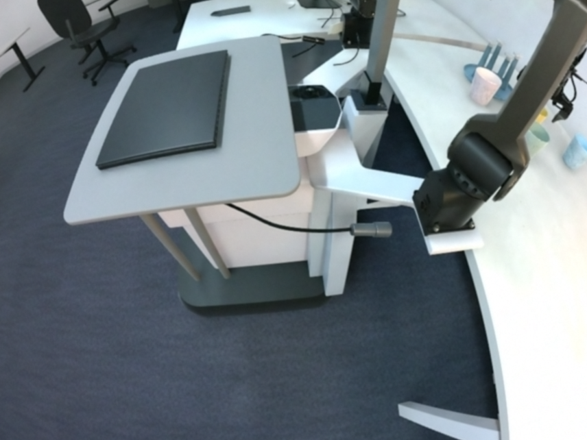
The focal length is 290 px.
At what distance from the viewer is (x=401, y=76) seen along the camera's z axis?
65.0 cm

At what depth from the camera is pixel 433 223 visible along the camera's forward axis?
38.4 centimetres

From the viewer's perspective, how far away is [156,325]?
3.522 feet

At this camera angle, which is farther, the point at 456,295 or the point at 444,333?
the point at 456,295

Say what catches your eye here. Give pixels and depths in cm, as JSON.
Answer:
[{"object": "blue cup stand", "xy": [470, 68], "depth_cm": 70.0}, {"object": "laptop", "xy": [147, 127], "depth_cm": 45.1}]

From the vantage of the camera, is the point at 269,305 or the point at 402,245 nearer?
the point at 269,305

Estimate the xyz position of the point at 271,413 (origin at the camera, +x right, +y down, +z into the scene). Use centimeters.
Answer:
(-8.4, 72.5, 90.4)

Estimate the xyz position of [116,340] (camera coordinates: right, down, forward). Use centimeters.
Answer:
(-79.6, 53.3, 103.3)

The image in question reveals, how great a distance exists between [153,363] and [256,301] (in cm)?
56.0

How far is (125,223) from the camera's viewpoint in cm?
132.4

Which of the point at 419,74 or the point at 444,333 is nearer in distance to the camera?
the point at 419,74

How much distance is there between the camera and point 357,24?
25.15 inches

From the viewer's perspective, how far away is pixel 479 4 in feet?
2.624

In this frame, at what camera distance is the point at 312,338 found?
3.434 feet

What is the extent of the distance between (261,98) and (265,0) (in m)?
0.878

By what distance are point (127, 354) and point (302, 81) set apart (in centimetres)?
124.3

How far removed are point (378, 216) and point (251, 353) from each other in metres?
0.823

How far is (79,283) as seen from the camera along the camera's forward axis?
45.80 inches
